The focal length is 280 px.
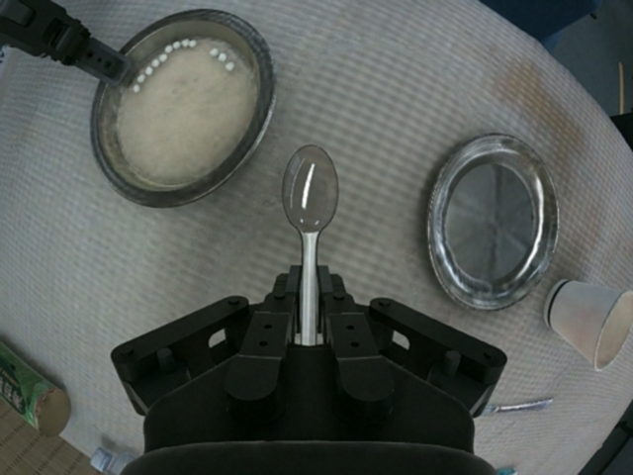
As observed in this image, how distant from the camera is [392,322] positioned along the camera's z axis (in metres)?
0.098

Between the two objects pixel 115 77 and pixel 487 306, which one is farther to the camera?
pixel 487 306

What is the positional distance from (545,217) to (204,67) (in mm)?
298

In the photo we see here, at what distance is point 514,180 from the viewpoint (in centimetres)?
18.9

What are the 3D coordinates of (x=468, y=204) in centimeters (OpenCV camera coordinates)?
(11.6, -2.5, 19.1)

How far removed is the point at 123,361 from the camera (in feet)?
0.209

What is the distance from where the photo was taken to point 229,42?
150 millimetres

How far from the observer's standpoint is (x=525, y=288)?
192mm

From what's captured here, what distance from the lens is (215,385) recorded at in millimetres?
63

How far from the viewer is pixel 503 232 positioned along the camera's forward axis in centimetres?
19.4

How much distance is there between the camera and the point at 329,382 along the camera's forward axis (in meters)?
0.067

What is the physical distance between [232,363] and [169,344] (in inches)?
1.19

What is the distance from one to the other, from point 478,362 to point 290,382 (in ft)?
0.183

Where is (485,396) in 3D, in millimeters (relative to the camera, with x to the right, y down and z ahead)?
(54, 51, 68)

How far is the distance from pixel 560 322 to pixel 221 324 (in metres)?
0.278

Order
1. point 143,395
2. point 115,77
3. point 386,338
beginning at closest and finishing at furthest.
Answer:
point 143,395, point 386,338, point 115,77

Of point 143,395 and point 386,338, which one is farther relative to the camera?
point 386,338
